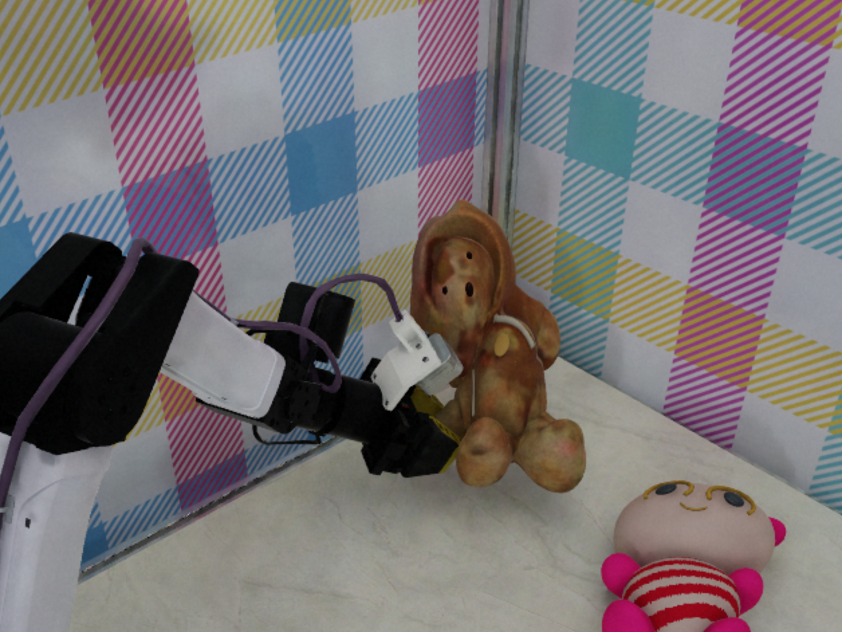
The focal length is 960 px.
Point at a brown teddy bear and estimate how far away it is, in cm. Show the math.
Position in the image: (512, 388)
Edge pixels: (457, 201), (517, 464)
Span in the image = √((517 − 457)² + (464 − 201)²) = 270 px
Physical span ≈ 25.2 cm
Depth = focal length × physical span ÷ span in the image = 960 × 25.2 ÷ 270 = 89.6 cm
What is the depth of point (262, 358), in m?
0.728
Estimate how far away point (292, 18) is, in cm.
87.0
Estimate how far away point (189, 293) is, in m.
0.590
